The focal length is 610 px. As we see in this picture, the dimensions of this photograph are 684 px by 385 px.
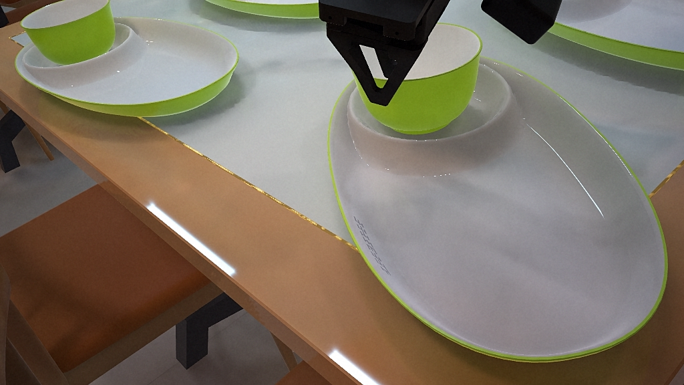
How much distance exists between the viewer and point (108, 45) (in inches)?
31.20

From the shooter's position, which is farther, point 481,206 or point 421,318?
point 481,206

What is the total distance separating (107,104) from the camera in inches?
24.38

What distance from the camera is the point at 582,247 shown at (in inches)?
15.26

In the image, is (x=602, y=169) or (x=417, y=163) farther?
(x=417, y=163)

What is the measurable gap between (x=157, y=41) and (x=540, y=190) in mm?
576

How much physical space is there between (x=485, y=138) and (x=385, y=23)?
0.152 meters

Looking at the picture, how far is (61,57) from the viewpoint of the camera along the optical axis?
767 mm

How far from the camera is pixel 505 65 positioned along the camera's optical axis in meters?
0.548

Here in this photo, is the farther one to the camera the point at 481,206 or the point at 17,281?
the point at 17,281

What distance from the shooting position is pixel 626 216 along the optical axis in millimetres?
384

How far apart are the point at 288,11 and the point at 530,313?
0.566 m

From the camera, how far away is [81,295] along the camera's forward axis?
0.901 metres

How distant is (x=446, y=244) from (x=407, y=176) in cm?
8.6

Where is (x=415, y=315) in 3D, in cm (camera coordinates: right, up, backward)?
(4.0, -6.7, -33.0)

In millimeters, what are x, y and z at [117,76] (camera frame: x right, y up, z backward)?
(-276, 143, -747)

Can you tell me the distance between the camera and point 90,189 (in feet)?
3.777
